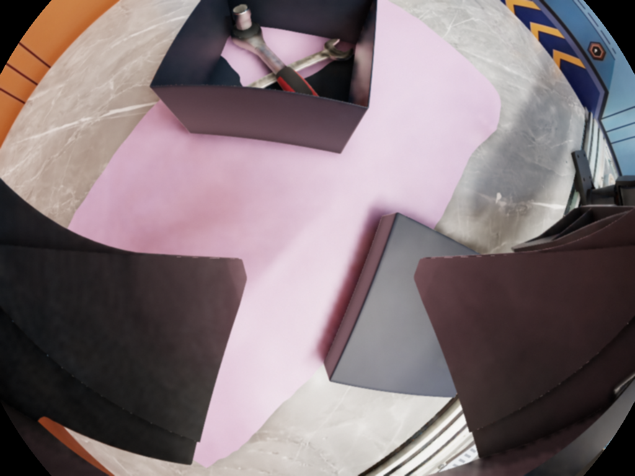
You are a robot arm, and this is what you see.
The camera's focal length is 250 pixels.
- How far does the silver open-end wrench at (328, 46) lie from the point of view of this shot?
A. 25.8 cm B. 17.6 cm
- B.
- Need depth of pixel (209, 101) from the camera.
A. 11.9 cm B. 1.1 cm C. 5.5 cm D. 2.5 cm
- A.
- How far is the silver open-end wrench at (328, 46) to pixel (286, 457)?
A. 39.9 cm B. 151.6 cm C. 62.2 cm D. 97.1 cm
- A.
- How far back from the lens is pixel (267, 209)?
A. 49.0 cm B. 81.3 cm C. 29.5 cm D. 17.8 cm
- D.
